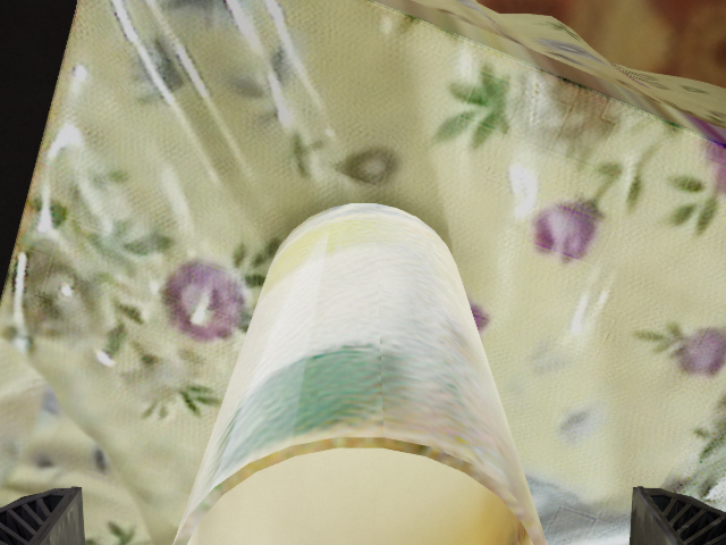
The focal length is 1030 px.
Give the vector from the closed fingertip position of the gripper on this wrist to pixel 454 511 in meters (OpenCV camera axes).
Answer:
(0.022, 0.008, 0.036)

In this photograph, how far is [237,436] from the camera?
7.12 inches

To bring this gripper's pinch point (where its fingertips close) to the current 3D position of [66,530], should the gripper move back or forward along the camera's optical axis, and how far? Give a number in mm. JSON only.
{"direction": "back", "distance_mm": 31}

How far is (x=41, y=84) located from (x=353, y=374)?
594 mm

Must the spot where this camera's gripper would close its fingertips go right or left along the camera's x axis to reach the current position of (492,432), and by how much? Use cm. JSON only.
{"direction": "right", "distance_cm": 2.5}

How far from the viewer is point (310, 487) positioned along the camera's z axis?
25.1cm

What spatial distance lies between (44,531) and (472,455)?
2.69 inches

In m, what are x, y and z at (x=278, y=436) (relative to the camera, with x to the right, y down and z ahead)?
(-0.014, 0.027, 0.171)

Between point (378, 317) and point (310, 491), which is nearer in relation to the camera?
point (378, 317)

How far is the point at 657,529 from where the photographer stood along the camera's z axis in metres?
0.160

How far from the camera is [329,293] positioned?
8.81 inches

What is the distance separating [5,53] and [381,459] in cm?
54.6

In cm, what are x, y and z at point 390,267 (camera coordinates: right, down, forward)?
(0.6, -0.1, 23.8)

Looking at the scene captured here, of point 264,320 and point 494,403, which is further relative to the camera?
point 264,320

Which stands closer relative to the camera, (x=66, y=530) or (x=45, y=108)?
(x=66, y=530)

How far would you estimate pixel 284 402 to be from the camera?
182 millimetres

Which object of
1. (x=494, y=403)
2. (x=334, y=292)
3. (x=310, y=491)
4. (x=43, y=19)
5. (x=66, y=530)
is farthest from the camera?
(x=43, y=19)

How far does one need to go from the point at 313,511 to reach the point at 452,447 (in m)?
0.084

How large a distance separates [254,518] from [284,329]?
4.5 cm

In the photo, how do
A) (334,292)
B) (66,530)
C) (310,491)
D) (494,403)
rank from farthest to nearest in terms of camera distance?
(310,491) > (334,292) > (494,403) > (66,530)

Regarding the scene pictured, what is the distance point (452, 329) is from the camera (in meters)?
0.220

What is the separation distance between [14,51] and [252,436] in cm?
60.3

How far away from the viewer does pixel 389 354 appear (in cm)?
19.4

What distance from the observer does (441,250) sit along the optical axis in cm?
27.4

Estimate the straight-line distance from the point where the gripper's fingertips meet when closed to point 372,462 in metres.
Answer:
0.067

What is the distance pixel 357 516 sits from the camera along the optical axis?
0.246 meters

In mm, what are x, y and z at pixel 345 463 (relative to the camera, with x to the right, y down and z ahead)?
(-4, 49, 263)
